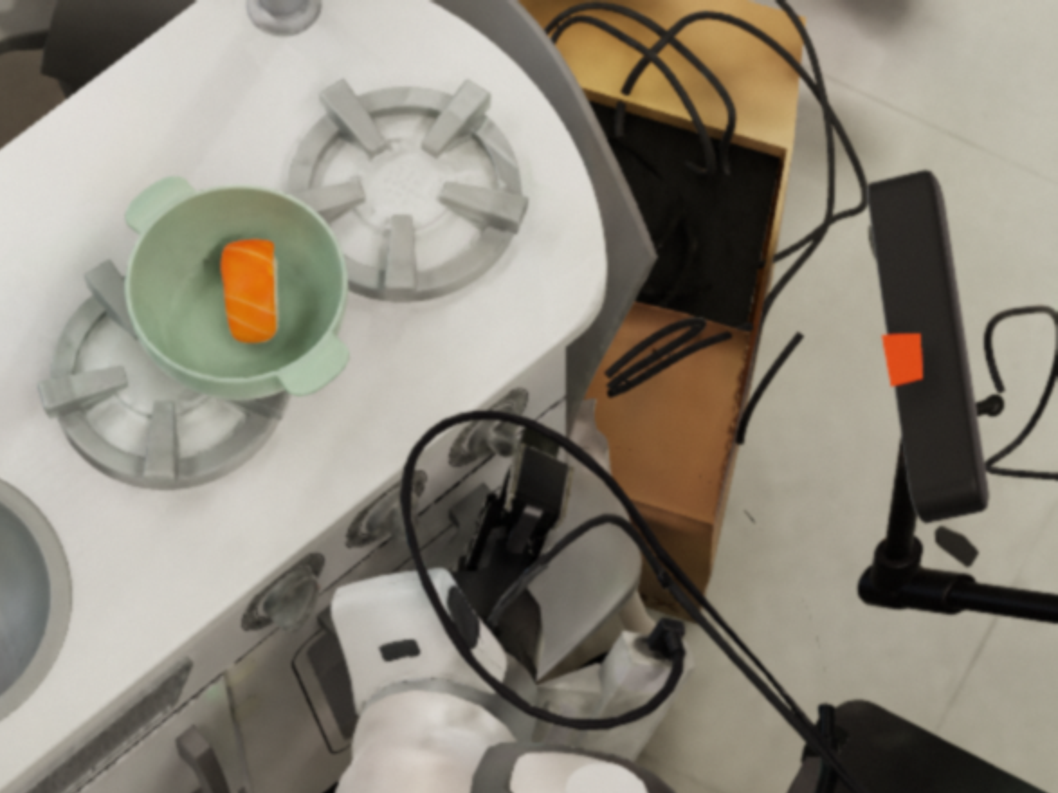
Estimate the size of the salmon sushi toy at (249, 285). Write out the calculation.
Physical span ≈ 5.6 cm
Opposite edges: (248, 239), (251, 342)
Apparent span = √((251 - 248)² + (342 - 239)²) = 103 px
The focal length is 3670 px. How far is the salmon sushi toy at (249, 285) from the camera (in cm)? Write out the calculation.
Depth = focal length · physical span / apparent span = 3670 · 5.6 / 103 = 199.5 cm
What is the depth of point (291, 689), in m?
2.139
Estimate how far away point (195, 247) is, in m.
2.001
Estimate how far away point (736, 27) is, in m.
2.806
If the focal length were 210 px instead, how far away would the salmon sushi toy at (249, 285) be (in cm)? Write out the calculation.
Depth = focal length · physical span / apparent span = 210 · 5.6 / 103 = 11.4 cm
